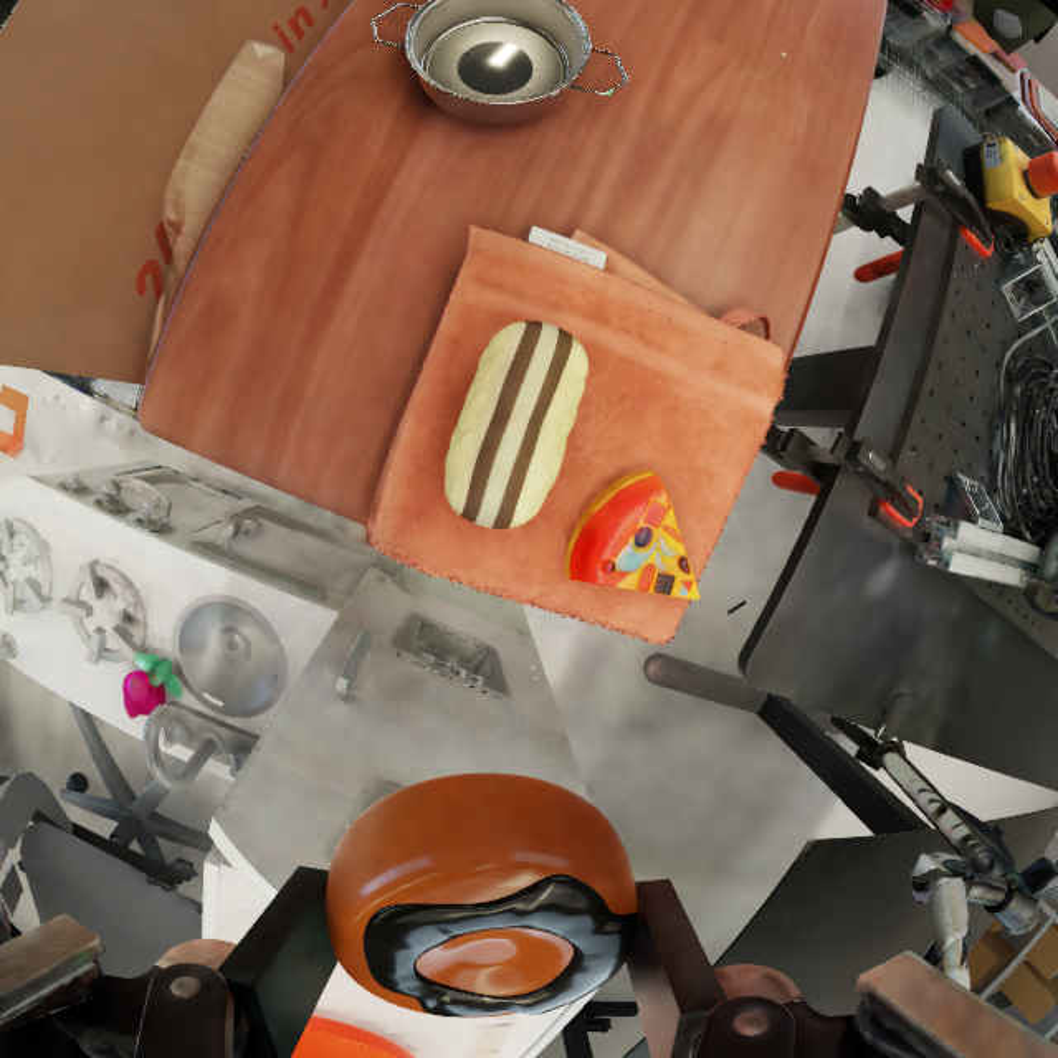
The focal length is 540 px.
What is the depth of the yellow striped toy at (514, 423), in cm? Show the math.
True size ≈ 8.4 cm
Opposite edges: (481, 525), (548, 324)
Apparent size = √((548 − 481)² + (525 − 324)²) = 212 px
Depth = focal length × true size / apparent size = 540 × 8.4 / 212 = 21.4 cm
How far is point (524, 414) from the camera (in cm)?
20.3
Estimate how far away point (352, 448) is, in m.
0.272
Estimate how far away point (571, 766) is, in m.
0.457
